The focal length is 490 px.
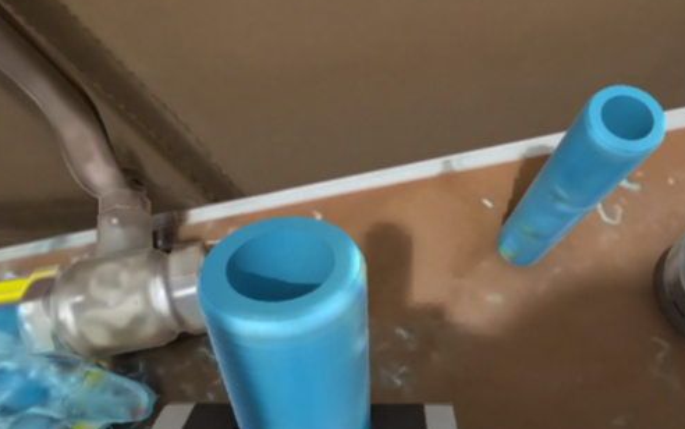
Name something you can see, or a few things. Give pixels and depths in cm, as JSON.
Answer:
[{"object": "metal ball valve", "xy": [93, 293], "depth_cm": 17.3}]

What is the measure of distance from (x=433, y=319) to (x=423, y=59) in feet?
0.41

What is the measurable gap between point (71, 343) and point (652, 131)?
190mm

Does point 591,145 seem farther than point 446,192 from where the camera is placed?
No

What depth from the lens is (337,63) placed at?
234 millimetres

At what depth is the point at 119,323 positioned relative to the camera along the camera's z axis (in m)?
0.17

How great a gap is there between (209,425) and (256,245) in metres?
0.03

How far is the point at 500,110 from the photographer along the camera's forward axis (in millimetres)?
292

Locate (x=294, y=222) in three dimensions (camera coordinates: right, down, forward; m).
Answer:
(-0.006, 0.001, 0.067)

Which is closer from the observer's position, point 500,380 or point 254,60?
point 500,380

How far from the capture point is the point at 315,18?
8.14 inches

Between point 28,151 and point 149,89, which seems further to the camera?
point 28,151

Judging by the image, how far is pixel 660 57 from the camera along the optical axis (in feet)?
0.86

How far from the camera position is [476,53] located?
0.24 metres

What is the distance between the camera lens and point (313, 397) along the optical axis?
60 millimetres

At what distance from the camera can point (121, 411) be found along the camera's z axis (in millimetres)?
180

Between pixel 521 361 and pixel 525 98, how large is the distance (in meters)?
0.16

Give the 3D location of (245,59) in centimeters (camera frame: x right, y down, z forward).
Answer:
(-4.1, -6.7, 22.2)
